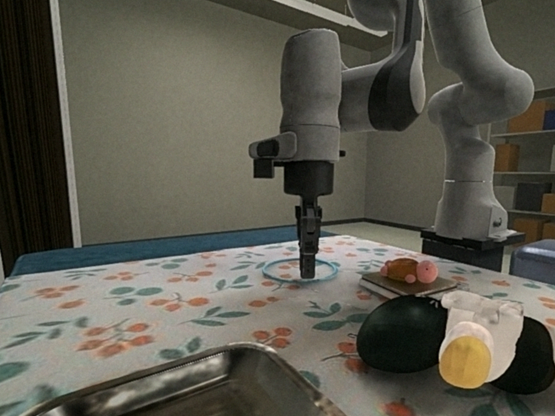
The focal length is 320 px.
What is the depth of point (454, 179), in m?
0.786
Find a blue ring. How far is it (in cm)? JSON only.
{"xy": [286, 280], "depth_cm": 50.0}
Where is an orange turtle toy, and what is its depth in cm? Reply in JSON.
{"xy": [410, 271], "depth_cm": 45.2}
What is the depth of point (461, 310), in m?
0.254
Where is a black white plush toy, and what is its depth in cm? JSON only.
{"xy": [405, 322], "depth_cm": 25.4}
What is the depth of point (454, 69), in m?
0.729
